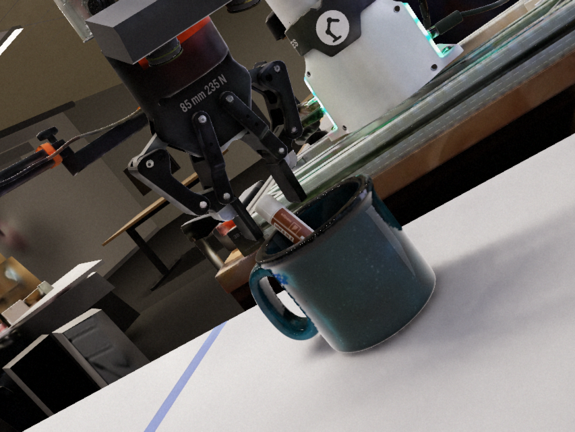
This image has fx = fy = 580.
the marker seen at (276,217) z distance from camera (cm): 44.9
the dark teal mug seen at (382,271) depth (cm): 39.1
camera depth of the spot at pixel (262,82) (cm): 43.2
